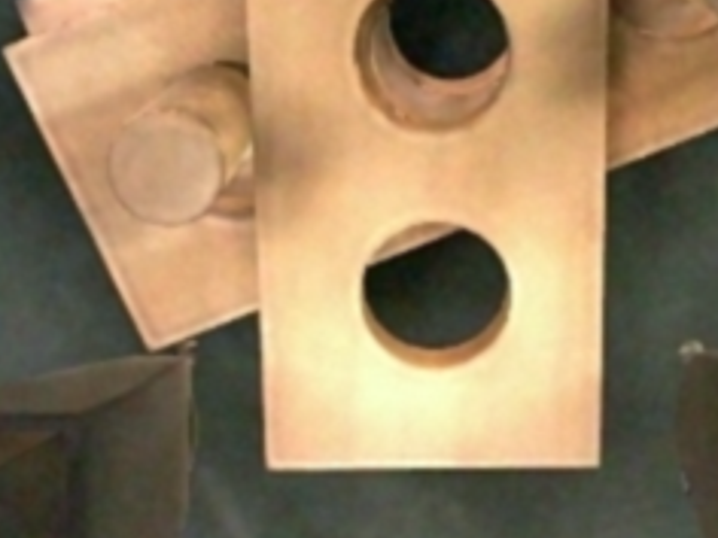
Prompt: I want the depth gap: how far behind the point at (13, 451) is the thin wooden strip seen at (345, 171)?
A. 1.4 in
B. 2.7 in
Response: A

Prompt: Range to the point at (585, 335)?
A. 1.1 in
B. 4.7 in
C. 9.4 in
D. 2.3 in
Response: B

Prompt: How far off is the point at (86, 320) from whoever took this picture?
A. 5.6 in
B. 2.8 in
C. 1.4 in
Response: A

